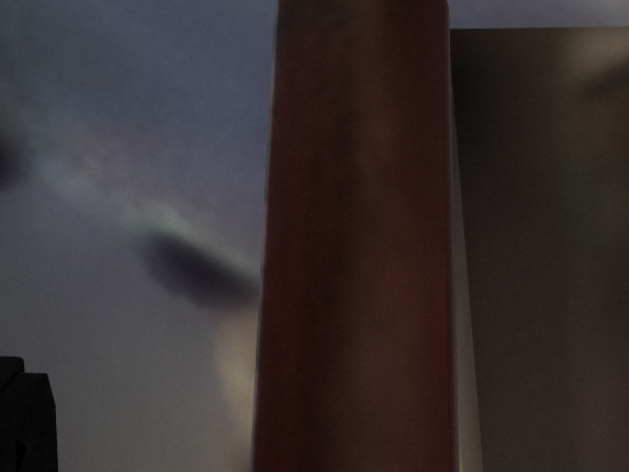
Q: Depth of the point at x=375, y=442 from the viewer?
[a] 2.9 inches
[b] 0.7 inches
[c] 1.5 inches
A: [a]
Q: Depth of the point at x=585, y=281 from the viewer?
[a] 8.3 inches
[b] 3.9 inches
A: [b]
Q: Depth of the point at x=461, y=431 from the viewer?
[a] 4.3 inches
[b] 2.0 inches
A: [a]
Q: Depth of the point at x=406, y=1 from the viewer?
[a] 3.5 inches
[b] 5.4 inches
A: [a]
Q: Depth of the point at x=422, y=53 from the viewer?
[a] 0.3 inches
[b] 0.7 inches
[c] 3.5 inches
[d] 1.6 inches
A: [c]
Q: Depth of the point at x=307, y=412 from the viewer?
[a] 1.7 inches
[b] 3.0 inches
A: [b]
